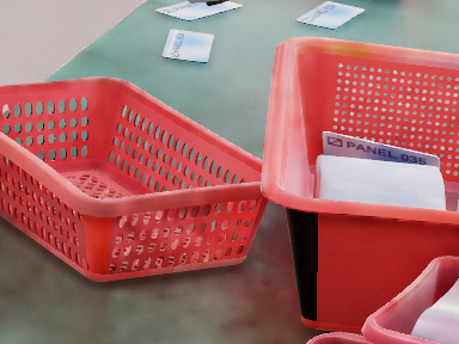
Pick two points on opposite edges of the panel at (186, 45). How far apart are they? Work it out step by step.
Actual span ≈ 3.5 cm
Edge pixels: (166, 43), (210, 49)
Span in pixels = √((210 − 166)² + (49 − 43)²) = 44 px
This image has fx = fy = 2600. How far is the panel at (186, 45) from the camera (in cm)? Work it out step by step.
Depth = focal length × actual span ÷ span in pixels = 2600 × 3.5 ÷ 44 = 206.8 cm
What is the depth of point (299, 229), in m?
1.501
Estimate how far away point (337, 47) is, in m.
1.810
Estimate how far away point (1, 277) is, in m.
1.551
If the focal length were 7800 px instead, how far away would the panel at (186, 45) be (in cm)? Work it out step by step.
Depth = focal length × actual span ÷ span in pixels = 7800 × 3.5 ÷ 44 = 620.5 cm
